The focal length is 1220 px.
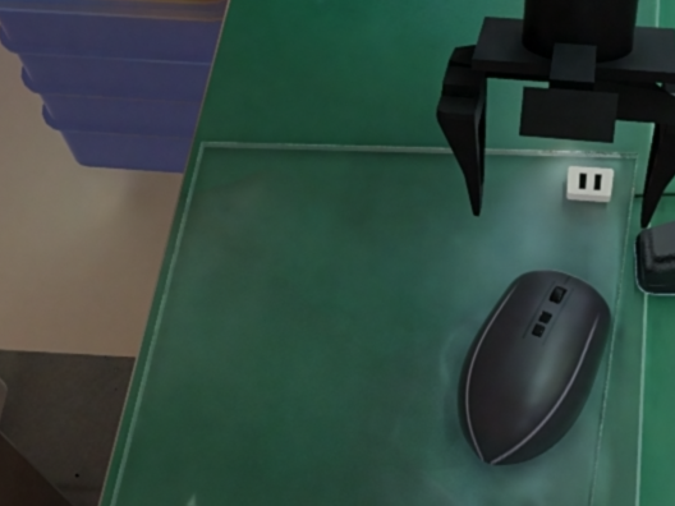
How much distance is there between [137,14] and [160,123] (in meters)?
0.243

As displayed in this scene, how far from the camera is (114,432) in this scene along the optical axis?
1350 mm

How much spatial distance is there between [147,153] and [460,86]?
1188 mm

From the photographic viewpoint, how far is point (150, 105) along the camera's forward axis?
166.4 cm

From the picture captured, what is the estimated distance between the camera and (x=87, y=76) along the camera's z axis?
1.627 meters

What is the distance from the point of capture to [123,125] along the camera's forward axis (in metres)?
1.719

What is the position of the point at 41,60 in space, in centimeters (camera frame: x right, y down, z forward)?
(-38.4, -25.0, 161.3)

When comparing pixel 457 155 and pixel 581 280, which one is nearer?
pixel 457 155

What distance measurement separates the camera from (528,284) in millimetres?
716

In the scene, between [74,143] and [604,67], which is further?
[74,143]

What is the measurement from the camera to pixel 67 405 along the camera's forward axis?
137.3 centimetres

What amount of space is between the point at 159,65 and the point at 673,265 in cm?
99.4

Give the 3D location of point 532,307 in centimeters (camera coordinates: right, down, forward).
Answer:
(11.3, 3.2, 70.0)

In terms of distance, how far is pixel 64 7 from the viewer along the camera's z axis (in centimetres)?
150.0

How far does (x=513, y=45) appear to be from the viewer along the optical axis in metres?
0.624

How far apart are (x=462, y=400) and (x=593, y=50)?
219 mm
